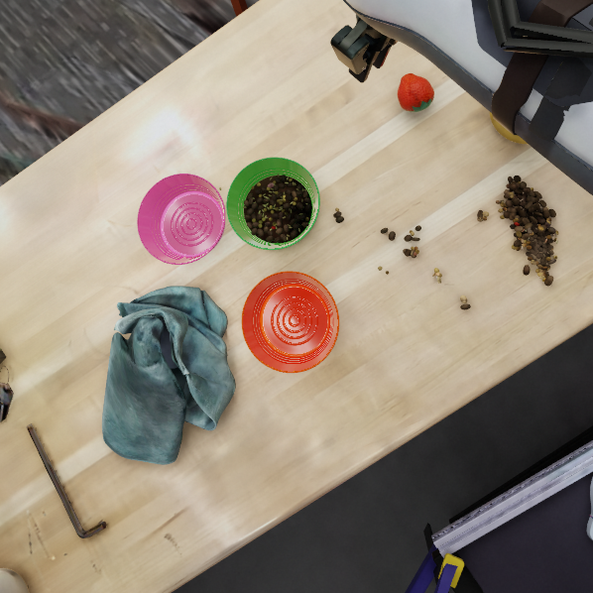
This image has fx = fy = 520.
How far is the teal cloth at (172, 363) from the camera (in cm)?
63.8
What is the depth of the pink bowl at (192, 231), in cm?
67.4
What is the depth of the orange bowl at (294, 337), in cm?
61.2
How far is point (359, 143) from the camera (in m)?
0.691
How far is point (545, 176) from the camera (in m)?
0.640
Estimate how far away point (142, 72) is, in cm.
186.1
